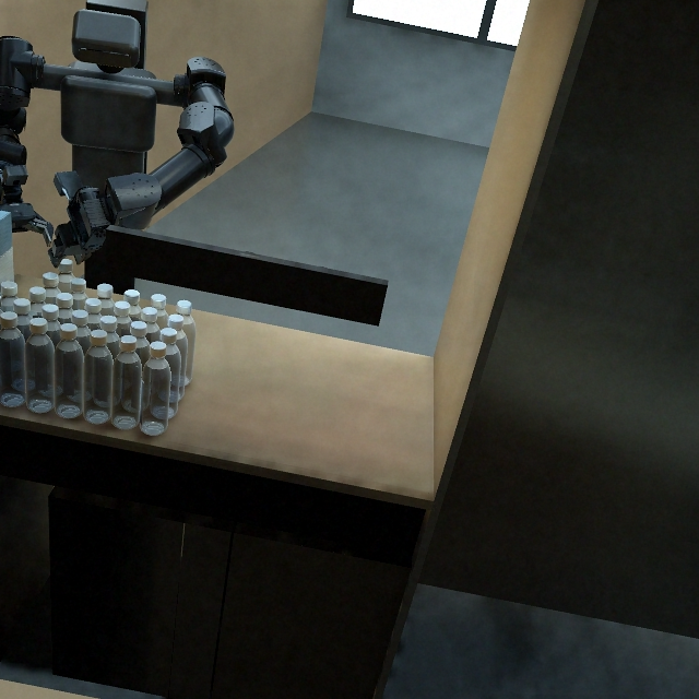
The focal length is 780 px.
Relative to the camera, the spot at column 639, row 392 is deeper than the spot at column 25, row 431 by 0.4 m.
Relative to the camera, the spot at column 95, row 156 is deeper than the water bottle at pixel column 102, row 376 by 0.5 m.
Seen from the camera, the long black bar at pixel column 230, row 264 lies at a depth of 1.4 m.
The Euclidean distance from the long black bar at pixel column 230, row 264 to the spot at column 11, row 587 measures 1.2 m.
Along the camera's viewing axis, the spot at column 582, row 243 is 1.9 m out.
The spot at column 590, row 382 is at a depth of 2.1 m.
